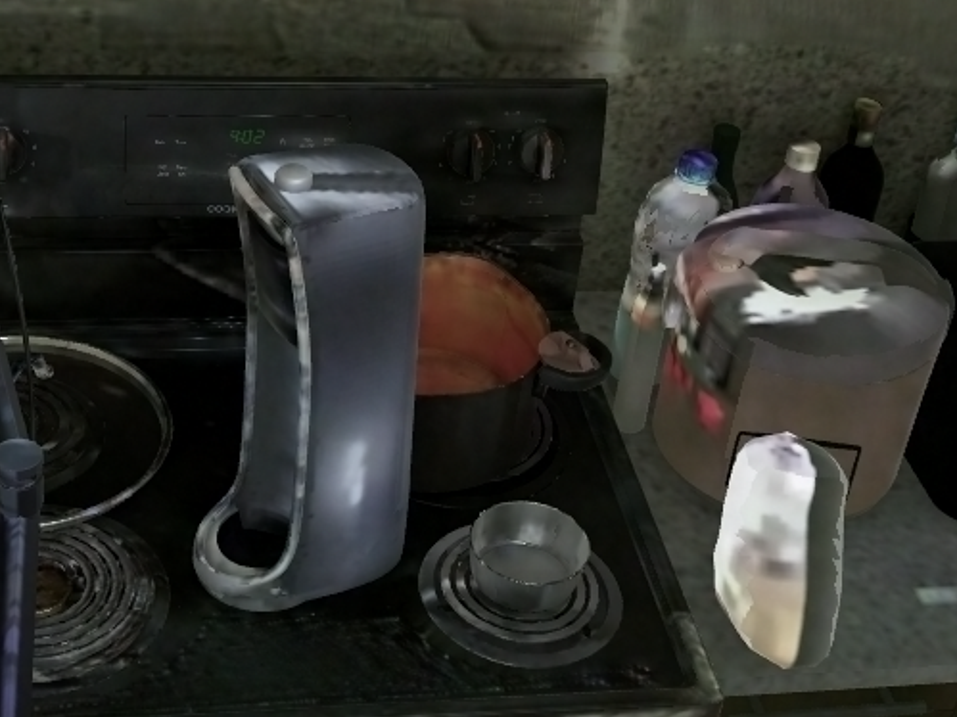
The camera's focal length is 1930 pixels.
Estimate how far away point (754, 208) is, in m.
2.003
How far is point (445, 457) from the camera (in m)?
1.832
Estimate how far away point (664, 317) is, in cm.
195.3
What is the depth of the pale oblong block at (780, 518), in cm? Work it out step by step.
Real size ≈ 21.1 cm
Opposite edges: (772, 661), (785, 433)
Apparent size = √((785 − 772)² + (661 − 433)²) = 228 px
Depth = focal length × real size ÷ apparent size = 1930 × 21.1 ÷ 228 = 178.6 cm
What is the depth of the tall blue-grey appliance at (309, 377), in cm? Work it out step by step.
Real size ≈ 15.1 cm
Opposite edges: (245, 371), (415, 387)
Apparent size = √((415 − 245)² + (387 − 371)²) = 171 px
Depth = focal length × real size ÷ apparent size = 1930 × 15.1 ÷ 171 = 170.4 cm
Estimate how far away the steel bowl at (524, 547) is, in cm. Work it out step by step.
Real size ≈ 11.3 cm
Opposite edges: (470, 555), (588, 555)
Apparent size = 588 − 470 = 118 px
Depth = focal length × real size ÷ apparent size = 1930 × 11.3 ÷ 118 = 184.8 cm
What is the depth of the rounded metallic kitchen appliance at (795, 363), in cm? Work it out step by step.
Real size ≈ 26.7 cm
Opposite edges: (659, 318), (920, 405)
Apparent size = √((920 − 659)² + (405 − 318)²) = 275 px
Depth = focal length × real size ÷ apparent size = 1930 × 26.7 ÷ 275 = 187.4 cm
